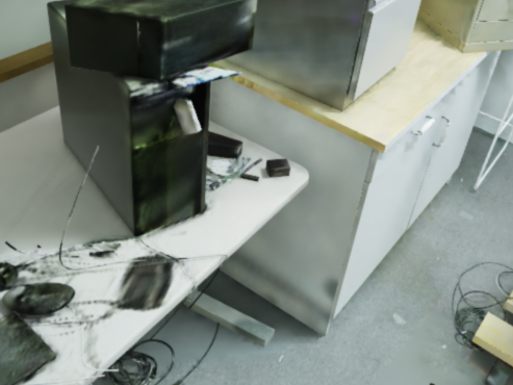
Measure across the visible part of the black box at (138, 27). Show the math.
Physical size ≈ 40.6 cm
Edges: (65, 19), (252, 40)
Apparent size = √((252 − 65)² + (40 − 19)²) = 188 px
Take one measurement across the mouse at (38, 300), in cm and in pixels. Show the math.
Physical size ≈ 6.9 cm
Edges: (38, 283), (38, 315)
Apparent size = 315 − 283 = 32 px
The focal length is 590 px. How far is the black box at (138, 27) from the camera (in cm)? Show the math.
Distance from the camera = focal length × physical size ÷ apparent size = 590 × 40.6 ÷ 188 = 127.4 cm
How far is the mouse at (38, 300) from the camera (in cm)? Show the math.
Distance from the camera = focal length × physical size ÷ apparent size = 590 × 6.9 ÷ 32 = 127.2 cm
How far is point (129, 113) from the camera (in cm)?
123.6
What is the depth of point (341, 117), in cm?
170.3
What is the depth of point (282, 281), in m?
2.17
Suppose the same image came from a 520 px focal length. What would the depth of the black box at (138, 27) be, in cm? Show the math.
Distance from the camera = focal length × physical size ÷ apparent size = 520 × 40.6 ÷ 188 = 112.3 cm
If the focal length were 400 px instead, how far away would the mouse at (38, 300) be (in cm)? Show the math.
Distance from the camera = focal length × physical size ÷ apparent size = 400 × 6.9 ÷ 32 = 86.2 cm
